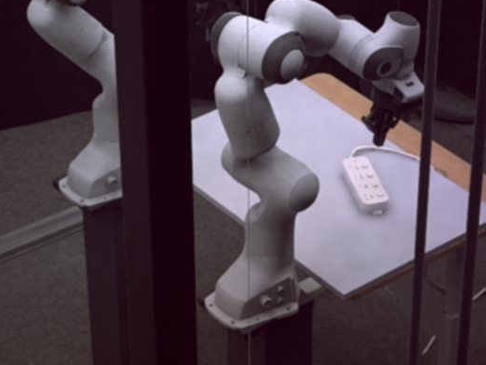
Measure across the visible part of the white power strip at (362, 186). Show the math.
True size ≈ 7.3 cm
Edge pixels: (352, 192), (378, 179)
Size in the image = sqrt((378 - 352)^2 + (192 - 179)^2) = 29 px
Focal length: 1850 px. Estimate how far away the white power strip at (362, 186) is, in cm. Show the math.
Depth = focal length * true size / size in the image = 1850 * 7.3 / 29 = 465.7 cm
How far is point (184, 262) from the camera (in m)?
2.813
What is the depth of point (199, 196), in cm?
579.2
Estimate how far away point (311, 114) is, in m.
4.871
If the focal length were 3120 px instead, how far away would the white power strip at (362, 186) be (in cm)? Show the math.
Depth = focal length * true size / size in the image = 3120 * 7.3 / 29 = 785.4 cm
